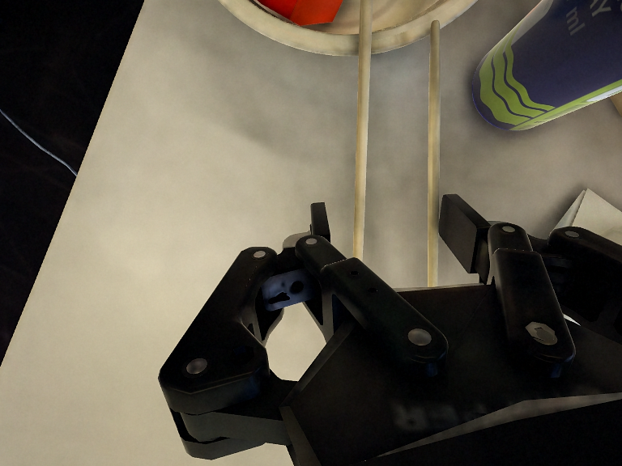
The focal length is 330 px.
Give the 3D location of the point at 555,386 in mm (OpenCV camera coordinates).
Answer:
(48, 30, 65)

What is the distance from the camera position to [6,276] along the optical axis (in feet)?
3.301

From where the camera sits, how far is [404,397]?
6.6cm

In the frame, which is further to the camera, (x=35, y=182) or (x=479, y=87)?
(x=35, y=182)

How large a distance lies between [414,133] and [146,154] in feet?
0.534

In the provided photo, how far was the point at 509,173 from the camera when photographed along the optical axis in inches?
7.76

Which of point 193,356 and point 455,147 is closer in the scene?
point 193,356

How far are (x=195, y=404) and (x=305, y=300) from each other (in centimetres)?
5.8

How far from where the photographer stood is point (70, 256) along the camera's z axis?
0.212m

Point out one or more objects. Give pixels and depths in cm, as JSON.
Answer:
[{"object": "chopsticks", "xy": [365, 64], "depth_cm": 13.7}, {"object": "chopstick", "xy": [431, 254], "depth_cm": 16.6}]

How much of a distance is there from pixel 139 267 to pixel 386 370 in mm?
187

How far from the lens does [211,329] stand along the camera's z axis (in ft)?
0.273

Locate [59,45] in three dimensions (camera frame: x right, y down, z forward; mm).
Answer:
(-716, -534, 951)

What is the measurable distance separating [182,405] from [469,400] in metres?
0.059

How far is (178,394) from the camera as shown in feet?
0.228

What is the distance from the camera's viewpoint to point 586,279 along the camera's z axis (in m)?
0.117

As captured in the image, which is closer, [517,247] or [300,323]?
[517,247]

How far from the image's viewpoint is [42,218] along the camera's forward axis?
989 mm
